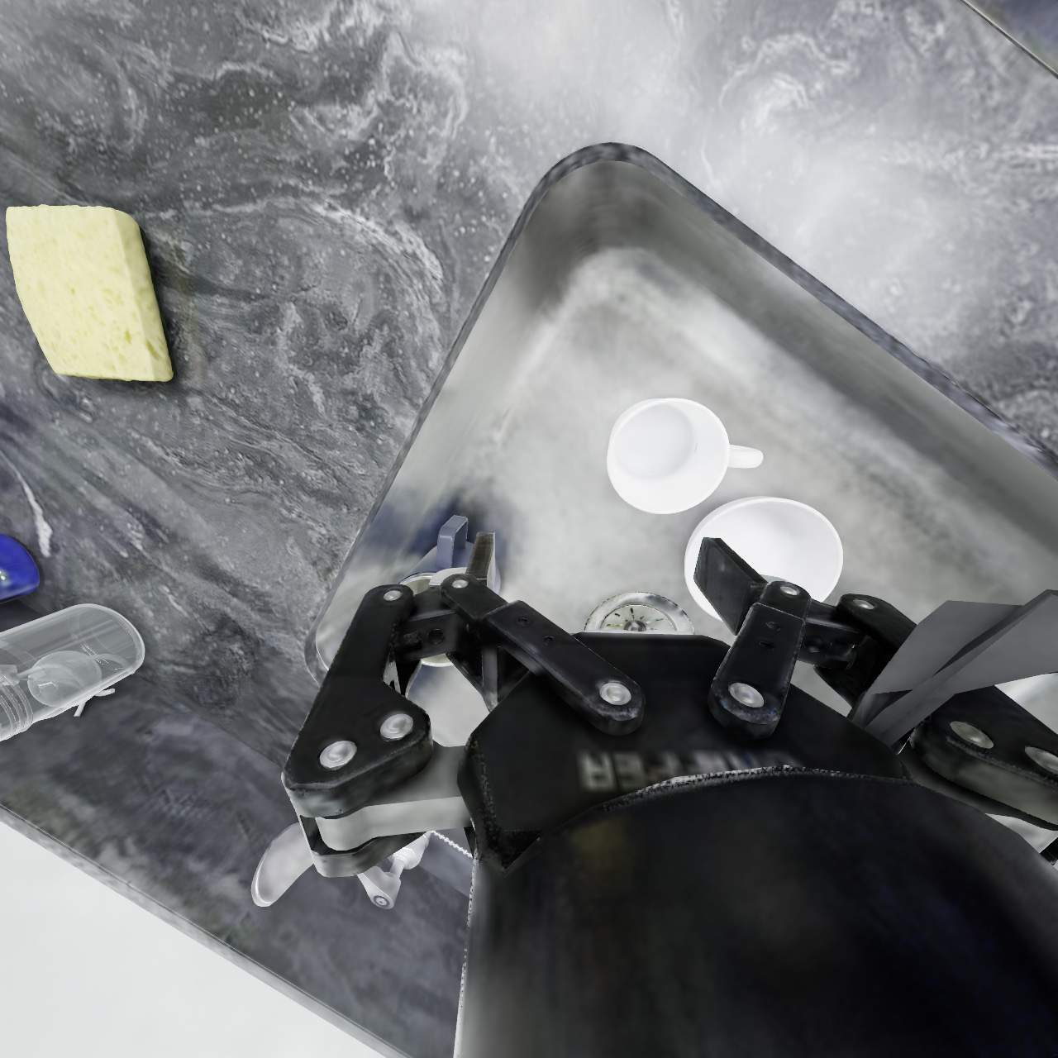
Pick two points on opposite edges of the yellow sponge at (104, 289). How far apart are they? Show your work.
Physical size ≈ 8.0 cm
Opposite edges: (23, 309), (155, 278)
Apparent size = √((155 − 23)² + (309 − 278)²) = 136 px
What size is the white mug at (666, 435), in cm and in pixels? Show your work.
Physical size ≈ 7.9 cm
Opposite edges: (644, 400), (705, 498)
Apparent size = √((705 − 644)² + (498 − 400)²) = 115 px
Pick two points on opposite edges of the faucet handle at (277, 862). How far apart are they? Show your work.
Physical size ≈ 2.7 cm
Opposite edges: (265, 850), (295, 880)
Apparent size = √((295 − 265)² + (880 − 850)²) = 42 px
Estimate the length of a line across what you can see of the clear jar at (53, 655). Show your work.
Physical size ≈ 7.0 cm
Opposite edges: (36, 619), (77, 703)
Apparent size = √((77 − 36)² + (703 − 619)²) = 93 px
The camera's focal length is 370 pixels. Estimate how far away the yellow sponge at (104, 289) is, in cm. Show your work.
Depth = focal length × physical size ÷ apparent size = 370 × 8.0 ÷ 136 = 21.8 cm
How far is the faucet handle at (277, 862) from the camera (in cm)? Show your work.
Depth = focal length × physical size ÷ apparent size = 370 × 2.7 ÷ 42 = 23.8 cm
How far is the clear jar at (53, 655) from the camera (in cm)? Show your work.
Depth = focal length × physical size ÷ apparent size = 370 × 7.0 ÷ 93 = 27.8 cm
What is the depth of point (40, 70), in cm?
19.5
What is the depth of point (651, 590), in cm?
39.0
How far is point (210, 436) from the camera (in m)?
0.248
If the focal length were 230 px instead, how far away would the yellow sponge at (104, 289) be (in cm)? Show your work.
Depth = focal length × physical size ÷ apparent size = 230 × 8.0 ÷ 136 = 13.5 cm
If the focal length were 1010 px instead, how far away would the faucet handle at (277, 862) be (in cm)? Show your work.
Depth = focal length × physical size ÷ apparent size = 1010 × 2.7 ÷ 42 = 64.9 cm
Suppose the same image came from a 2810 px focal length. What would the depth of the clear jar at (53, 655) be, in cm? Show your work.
Depth = focal length × physical size ÷ apparent size = 2810 × 7.0 ÷ 93 = 211.5 cm
